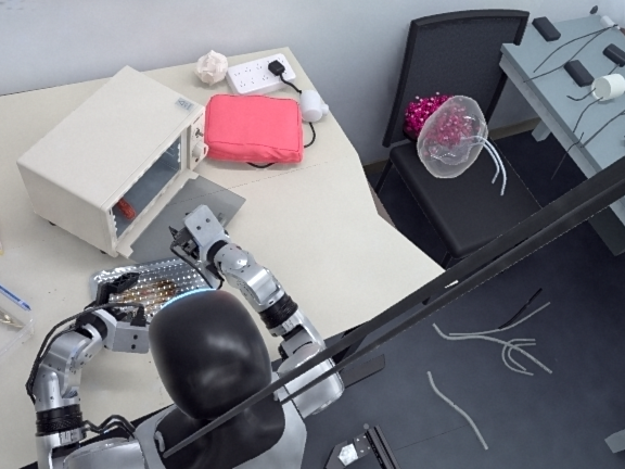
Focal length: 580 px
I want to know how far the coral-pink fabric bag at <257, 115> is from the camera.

1.30 m

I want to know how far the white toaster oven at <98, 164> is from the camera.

1.03 m

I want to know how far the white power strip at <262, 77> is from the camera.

1.43 m

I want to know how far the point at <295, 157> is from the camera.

1.31 m

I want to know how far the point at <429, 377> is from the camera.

1.95 m

